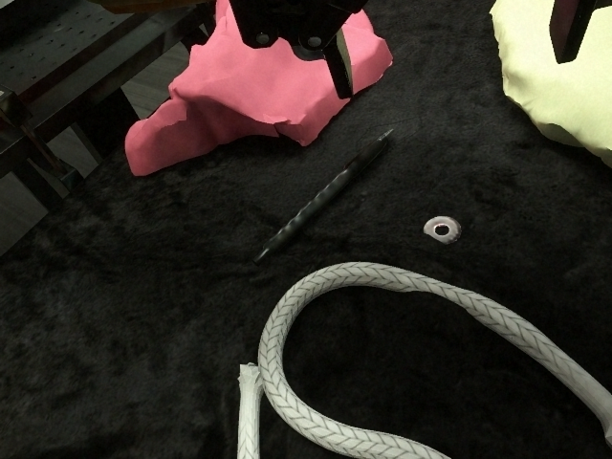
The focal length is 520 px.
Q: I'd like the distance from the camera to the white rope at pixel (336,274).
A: ~302mm
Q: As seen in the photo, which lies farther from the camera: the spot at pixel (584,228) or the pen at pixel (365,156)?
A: The pen at pixel (365,156)
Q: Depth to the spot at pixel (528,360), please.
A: ~259mm
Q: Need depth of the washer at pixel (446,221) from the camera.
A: ~322mm
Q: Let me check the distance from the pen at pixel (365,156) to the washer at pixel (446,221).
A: ~77mm
